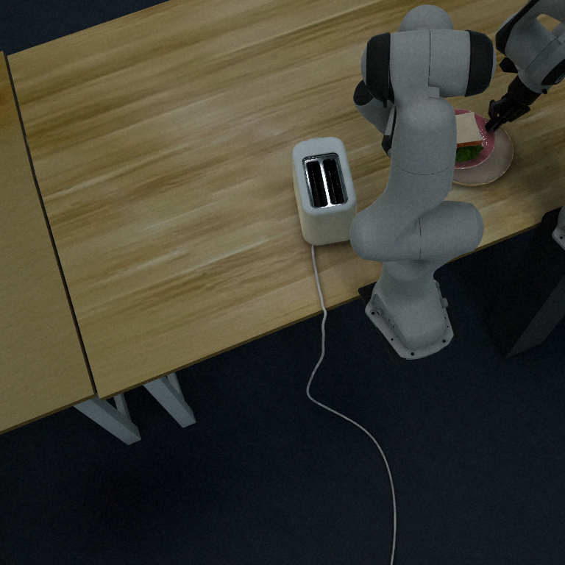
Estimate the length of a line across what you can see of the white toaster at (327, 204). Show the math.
Actual span: about 26.5 cm
Endpoints: (315, 138), (334, 242)
Span in pixels = sqrt((334 - 315)^2 + (242 - 138)^2) = 106 px
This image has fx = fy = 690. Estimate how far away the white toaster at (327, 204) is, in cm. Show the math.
Depth = focal length * actual span / span in pixels = 690 * 26.5 / 106 = 172.5 cm
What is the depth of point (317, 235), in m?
1.718
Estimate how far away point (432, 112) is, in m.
1.097
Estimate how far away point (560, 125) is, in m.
1.870
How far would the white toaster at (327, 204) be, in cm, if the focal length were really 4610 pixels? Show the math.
Depth = focal length * actual span / span in pixels = 4610 * 26.5 / 106 = 1152.5 cm
